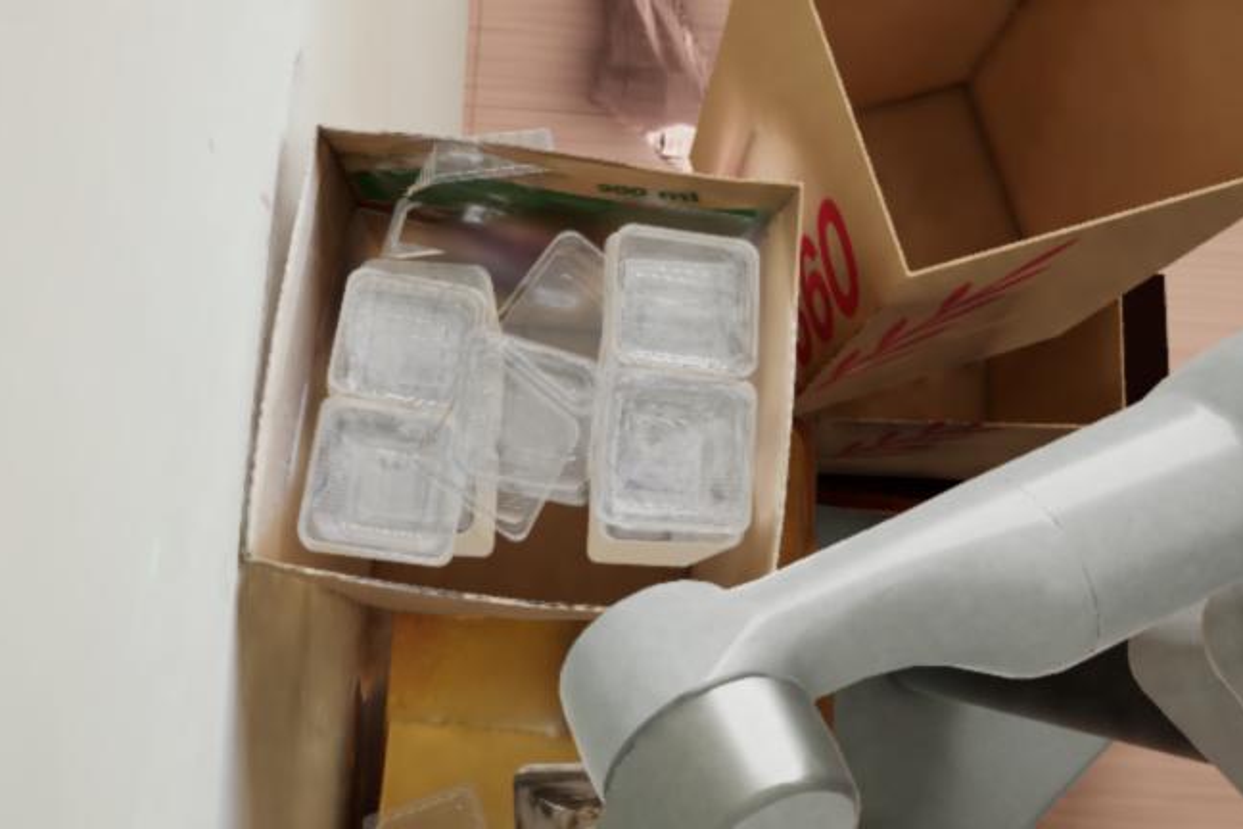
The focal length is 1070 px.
The real-world width of the clear container at column 501, row 446 is close to 92mm.
A string stretched from the clear container at column 501, row 446 to the clear containers at column 660, row 425 would measure 129mm.
The image puts the clear container at column 501, row 446 at a depth of 653mm.
The distance from the camera to the clear containers at column 660, row 425 comes out to 732mm.
